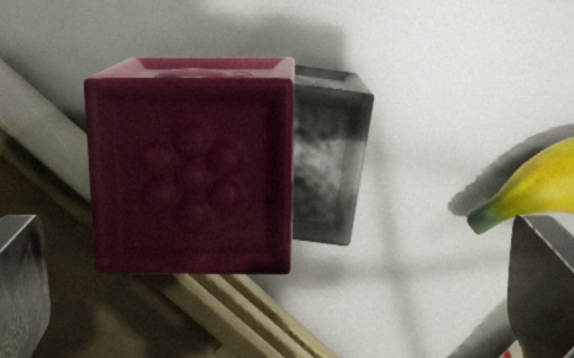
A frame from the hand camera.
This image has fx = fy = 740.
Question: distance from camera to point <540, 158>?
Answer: ~28.4 cm

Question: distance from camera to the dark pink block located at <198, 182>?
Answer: ~19.5 cm

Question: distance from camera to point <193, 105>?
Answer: ~19.1 cm

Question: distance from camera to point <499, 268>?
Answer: ~31.7 cm

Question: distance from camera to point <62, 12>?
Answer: ~28.7 cm

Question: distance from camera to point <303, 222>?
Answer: ~25.6 cm

